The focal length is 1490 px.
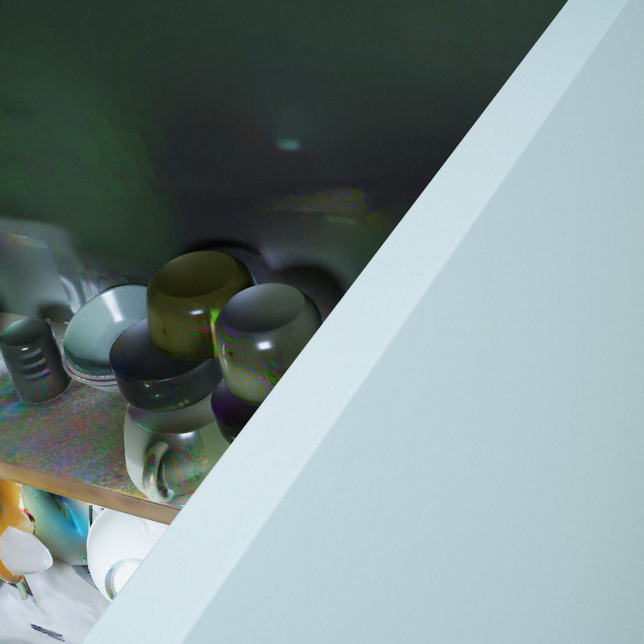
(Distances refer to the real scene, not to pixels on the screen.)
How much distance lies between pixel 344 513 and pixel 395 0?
506 mm

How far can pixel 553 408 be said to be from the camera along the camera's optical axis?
47.8 centimetres

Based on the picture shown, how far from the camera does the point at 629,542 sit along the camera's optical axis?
1.939 ft

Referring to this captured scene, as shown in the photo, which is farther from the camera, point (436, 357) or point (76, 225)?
point (76, 225)

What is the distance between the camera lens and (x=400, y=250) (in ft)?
1.27

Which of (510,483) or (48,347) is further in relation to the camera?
(48,347)

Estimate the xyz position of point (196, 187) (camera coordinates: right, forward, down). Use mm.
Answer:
(-80, 956, -86)

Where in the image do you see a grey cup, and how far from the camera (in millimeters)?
(33, 369), 1012 millimeters

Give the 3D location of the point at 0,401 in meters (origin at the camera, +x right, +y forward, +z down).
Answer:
(-0.225, 1.040, 0.055)

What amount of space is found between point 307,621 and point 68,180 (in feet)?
2.33

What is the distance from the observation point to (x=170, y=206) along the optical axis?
977mm

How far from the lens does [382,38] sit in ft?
2.70

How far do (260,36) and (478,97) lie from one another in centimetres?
13.5

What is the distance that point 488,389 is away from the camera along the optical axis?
1.386 feet

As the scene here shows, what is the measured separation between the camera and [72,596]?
4.460 ft

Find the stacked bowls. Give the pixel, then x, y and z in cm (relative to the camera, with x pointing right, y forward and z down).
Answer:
(112, 384), at (-14.0, 99.2, 4.2)

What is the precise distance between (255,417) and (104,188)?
2.221 feet

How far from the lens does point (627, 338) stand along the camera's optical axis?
54.4 cm
